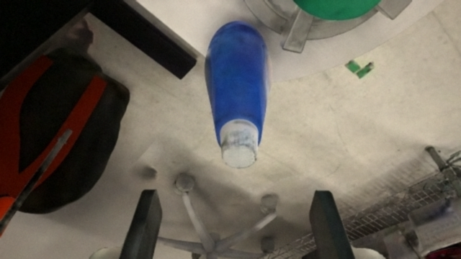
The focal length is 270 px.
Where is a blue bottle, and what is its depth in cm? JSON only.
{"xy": [225, 61], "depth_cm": 18.3}
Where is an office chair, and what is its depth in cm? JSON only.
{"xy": [208, 249], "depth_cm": 112.7}
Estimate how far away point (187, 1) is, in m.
0.22
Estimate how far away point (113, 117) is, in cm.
68.4
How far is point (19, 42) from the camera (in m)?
0.39
